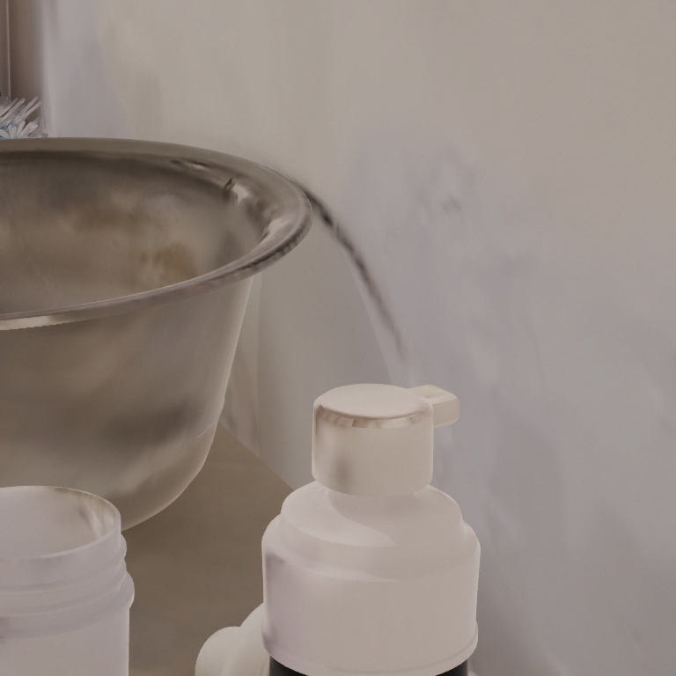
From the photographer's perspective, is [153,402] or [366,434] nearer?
[366,434]

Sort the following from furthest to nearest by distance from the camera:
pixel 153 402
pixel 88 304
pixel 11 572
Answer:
pixel 153 402, pixel 88 304, pixel 11 572

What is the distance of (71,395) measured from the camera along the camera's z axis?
71.8 centimetres

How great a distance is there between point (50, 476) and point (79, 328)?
52 mm

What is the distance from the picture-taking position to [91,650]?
51.0cm

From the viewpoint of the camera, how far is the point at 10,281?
0.88 m

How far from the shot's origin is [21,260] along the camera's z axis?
882 mm

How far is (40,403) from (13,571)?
22.0 cm

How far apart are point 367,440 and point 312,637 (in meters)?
0.04

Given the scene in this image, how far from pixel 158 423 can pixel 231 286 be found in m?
0.05

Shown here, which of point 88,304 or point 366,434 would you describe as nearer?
point 366,434

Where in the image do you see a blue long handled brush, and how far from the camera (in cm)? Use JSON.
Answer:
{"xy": [7, 130], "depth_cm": 119.8}

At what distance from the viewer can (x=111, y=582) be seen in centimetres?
51.4

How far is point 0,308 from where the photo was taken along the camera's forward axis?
88.5 centimetres

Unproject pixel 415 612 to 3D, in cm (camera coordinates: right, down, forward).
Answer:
(1.6, 5.8, 50.6)

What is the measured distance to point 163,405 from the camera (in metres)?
0.74

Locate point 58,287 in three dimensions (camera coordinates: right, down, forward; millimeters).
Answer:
(-103, -19, 882)

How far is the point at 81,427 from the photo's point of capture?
726mm
